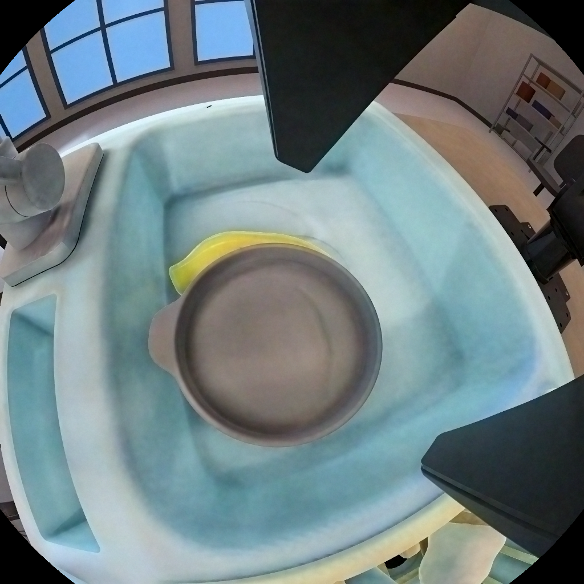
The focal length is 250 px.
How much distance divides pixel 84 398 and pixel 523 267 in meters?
0.197

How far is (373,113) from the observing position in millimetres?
146

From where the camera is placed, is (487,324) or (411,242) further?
(411,242)

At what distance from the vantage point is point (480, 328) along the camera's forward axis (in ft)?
0.362

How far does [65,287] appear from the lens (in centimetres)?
6.6

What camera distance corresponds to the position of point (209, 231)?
0.505ft

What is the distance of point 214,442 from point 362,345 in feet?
0.273

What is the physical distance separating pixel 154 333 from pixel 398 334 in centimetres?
12.4

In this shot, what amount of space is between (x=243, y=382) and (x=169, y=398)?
47 mm

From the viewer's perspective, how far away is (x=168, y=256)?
5.57 inches

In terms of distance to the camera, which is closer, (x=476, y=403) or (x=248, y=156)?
(x=476, y=403)

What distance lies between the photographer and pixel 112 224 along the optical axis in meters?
0.081

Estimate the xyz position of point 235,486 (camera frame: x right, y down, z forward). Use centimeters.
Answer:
(-2.4, 8.5, 8.4)

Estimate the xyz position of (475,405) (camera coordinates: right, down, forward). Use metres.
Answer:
(0.077, 0.048, 0.078)

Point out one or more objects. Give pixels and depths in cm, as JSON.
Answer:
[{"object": "can", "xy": [296, 384], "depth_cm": 7.2}]

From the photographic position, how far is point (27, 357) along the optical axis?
6.2cm

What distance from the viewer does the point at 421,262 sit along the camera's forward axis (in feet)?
0.475

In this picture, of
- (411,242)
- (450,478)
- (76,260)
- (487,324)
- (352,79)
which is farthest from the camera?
(411,242)
